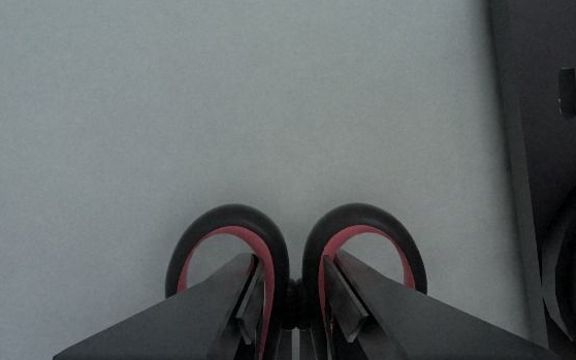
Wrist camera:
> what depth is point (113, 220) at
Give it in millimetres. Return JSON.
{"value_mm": 184}
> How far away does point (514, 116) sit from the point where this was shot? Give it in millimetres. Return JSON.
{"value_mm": 176}
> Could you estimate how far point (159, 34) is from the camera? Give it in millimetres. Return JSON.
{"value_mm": 176}
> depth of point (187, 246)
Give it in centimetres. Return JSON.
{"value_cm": 14.1}
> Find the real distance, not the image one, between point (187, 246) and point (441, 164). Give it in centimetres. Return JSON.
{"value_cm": 8.9}
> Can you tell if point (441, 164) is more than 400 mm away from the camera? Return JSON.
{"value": false}
